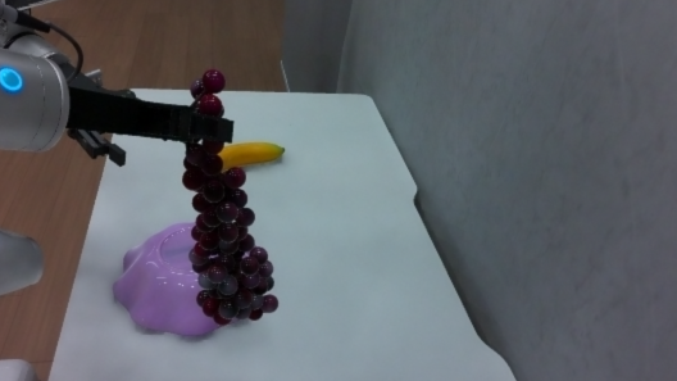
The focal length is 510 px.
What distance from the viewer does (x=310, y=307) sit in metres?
0.75

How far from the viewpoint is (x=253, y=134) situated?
3.654 feet

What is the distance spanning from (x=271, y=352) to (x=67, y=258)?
4.371 feet

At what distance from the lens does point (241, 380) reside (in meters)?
0.64

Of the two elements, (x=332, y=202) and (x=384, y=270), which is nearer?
(x=384, y=270)

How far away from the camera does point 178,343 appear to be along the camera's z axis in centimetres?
67.3

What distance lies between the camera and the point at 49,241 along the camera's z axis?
5.801 feet

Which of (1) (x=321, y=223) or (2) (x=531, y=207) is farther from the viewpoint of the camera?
(1) (x=321, y=223)

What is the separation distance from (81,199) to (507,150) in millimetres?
1746

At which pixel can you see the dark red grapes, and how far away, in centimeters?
(230, 285), 46.7 centimeters

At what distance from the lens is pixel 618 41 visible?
1.772 ft

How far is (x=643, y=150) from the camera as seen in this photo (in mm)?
510

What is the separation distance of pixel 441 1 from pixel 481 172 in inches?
13.58

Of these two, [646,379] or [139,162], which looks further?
[139,162]

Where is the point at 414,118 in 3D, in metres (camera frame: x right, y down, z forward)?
(0.156, -0.147, 1.067)

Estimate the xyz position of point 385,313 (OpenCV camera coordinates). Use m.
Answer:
(0.069, 0.184, 0.763)

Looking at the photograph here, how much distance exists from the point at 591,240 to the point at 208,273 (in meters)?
0.41

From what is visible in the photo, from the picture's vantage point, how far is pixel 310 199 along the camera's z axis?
95.8 centimetres
